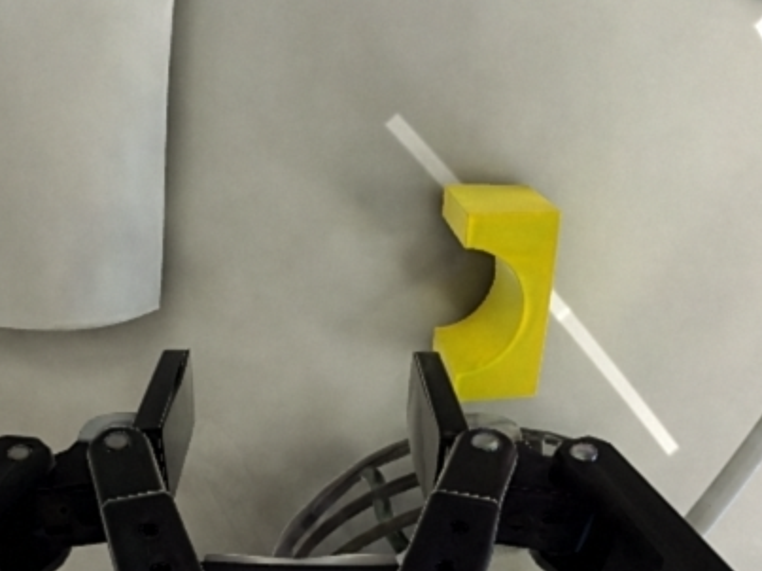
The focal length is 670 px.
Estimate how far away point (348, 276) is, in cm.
22.1
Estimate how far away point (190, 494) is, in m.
0.249
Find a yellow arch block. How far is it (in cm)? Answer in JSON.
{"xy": [509, 225], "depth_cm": 18.1}
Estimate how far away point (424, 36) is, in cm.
19.8
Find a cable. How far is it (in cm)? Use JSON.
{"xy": [747, 456], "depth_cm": 12.4}
